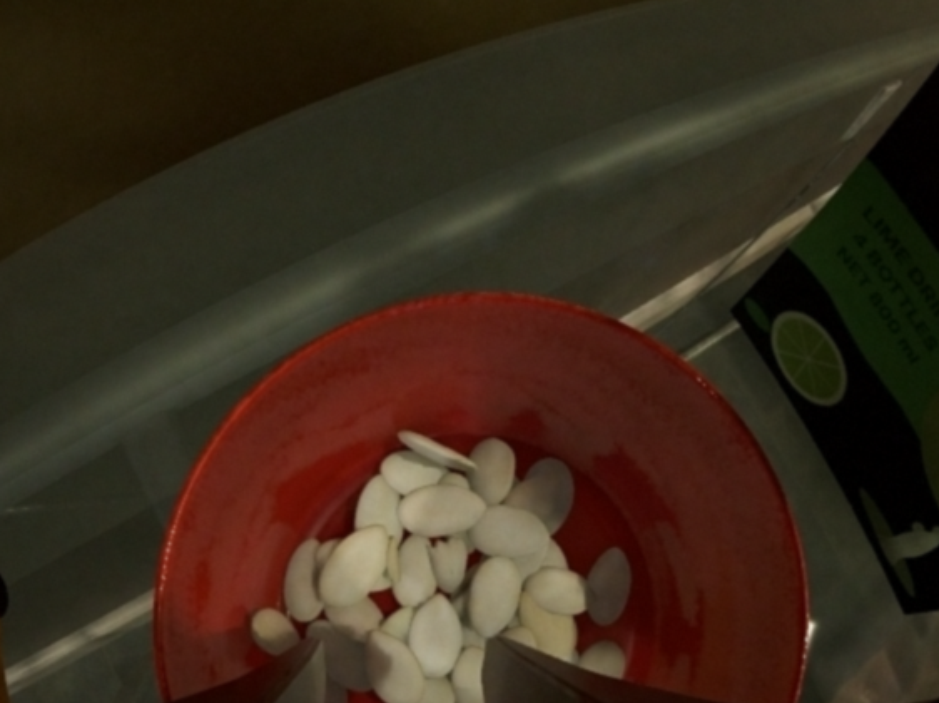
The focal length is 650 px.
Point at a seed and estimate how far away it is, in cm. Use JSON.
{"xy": [391, 663], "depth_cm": 13.5}
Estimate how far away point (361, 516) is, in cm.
14.8
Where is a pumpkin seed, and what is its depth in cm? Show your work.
Location: (493, 583)
Opposite edges: (483, 637), (503, 556)
Apparent size = sqrt((503 - 483)^2 + (637 - 556)^2) = 83 px
Real size: about 1.9 cm
Distance from the camera = focal length * real size / apparent size = 650 * 1.9 / 83 = 14.9 cm
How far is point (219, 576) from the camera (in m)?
0.120
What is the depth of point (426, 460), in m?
0.154
